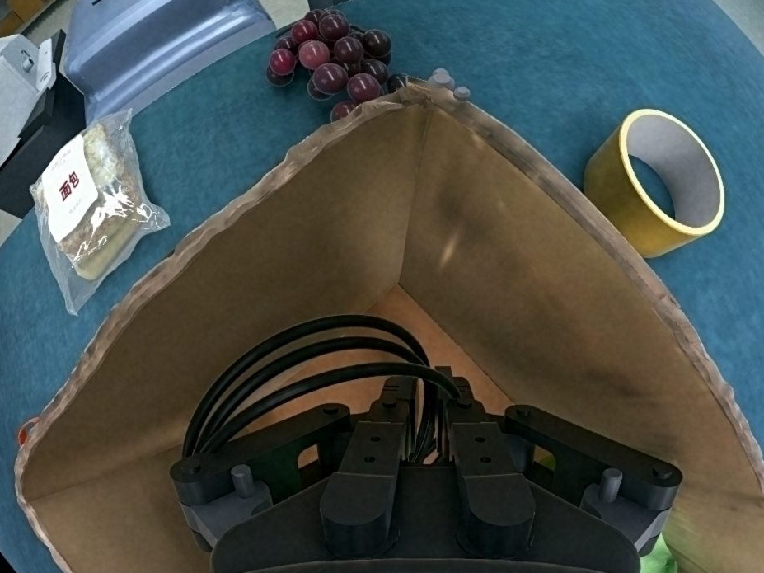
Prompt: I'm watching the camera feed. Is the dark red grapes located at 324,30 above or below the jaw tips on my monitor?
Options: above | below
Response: above

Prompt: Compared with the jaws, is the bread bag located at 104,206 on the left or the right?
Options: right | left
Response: left

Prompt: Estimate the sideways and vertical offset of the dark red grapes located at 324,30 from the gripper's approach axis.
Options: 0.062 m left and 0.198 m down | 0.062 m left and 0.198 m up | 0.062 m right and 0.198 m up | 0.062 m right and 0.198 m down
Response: 0.062 m left and 0.198 m up

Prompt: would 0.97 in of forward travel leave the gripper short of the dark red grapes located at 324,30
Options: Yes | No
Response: Yes

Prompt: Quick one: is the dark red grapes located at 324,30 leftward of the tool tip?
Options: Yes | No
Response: Yes

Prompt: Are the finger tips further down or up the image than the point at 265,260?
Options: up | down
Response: down

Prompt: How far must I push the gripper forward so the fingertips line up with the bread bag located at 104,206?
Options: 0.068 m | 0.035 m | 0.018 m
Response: 0.018 m

